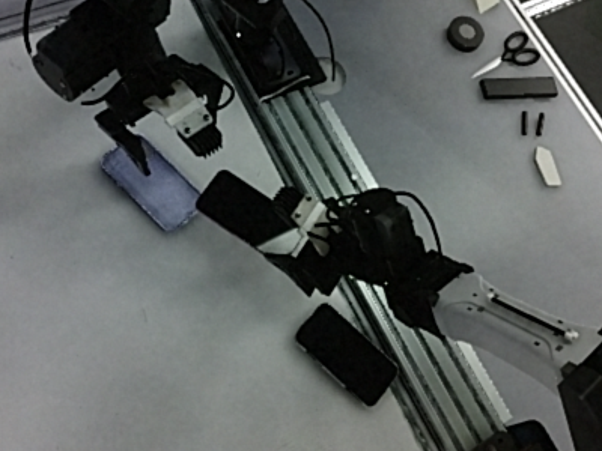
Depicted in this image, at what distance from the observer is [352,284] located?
987 mm

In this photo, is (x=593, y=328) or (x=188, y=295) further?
(x=188, y=295)

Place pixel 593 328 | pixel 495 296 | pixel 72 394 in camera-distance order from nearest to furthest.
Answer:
pixel 593 328, pixel 495 296, pixel 72 394

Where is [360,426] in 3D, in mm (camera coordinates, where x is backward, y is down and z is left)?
(-922, 270, -83)

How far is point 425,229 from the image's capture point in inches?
39.89

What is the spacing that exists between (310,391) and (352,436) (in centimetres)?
8.2

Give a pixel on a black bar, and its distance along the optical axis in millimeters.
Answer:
(533, 87), 1114 millimeters

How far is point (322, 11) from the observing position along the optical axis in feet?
3.629

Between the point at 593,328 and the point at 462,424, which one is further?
the point at 462,424

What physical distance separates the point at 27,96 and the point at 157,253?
0.999 feet

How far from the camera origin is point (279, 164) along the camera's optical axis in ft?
3.406

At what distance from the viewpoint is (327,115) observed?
1045 mm

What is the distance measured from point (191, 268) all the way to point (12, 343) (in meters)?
0.238

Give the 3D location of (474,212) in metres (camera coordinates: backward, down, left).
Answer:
(-1.036, -0.021, -0.278)

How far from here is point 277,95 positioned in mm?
1038

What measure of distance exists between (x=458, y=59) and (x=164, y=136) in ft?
1.708

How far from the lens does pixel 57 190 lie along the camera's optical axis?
37.42 inches

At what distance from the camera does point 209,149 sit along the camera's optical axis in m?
0.727
